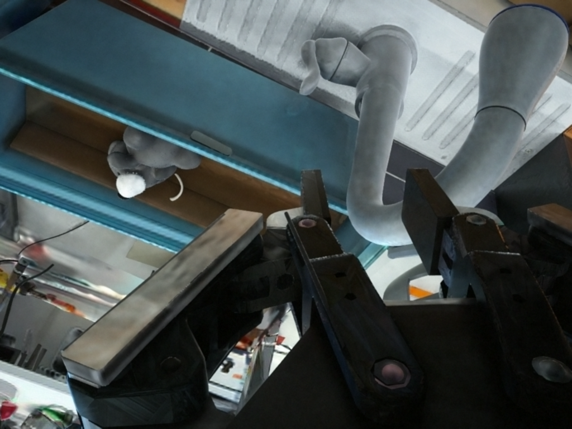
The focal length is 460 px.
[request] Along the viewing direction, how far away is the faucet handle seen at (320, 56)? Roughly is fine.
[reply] 33cm
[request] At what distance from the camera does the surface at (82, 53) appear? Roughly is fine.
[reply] 28cm
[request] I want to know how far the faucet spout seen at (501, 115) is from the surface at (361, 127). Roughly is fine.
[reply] 11cm
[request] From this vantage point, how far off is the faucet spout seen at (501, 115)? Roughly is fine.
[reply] 19cm
